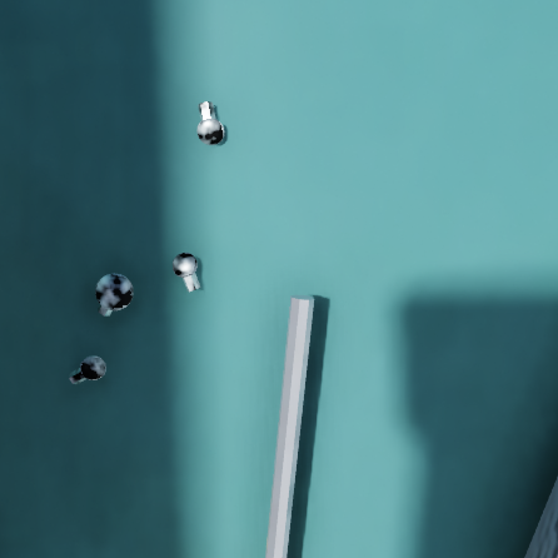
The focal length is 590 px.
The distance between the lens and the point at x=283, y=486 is 10 centimeters.
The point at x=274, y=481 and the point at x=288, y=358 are 2 centimeters apart.
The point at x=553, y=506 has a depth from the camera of 10 centimeters.
